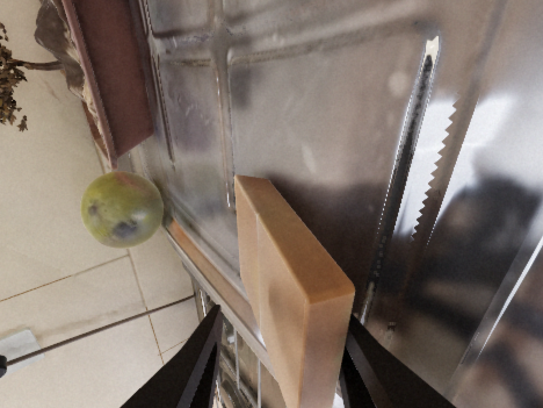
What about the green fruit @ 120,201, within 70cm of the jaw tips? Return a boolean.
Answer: True
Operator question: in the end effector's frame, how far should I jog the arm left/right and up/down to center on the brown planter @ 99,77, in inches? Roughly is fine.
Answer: 7 to the left and 3 up
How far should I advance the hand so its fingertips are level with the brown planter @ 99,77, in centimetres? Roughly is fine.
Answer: 21
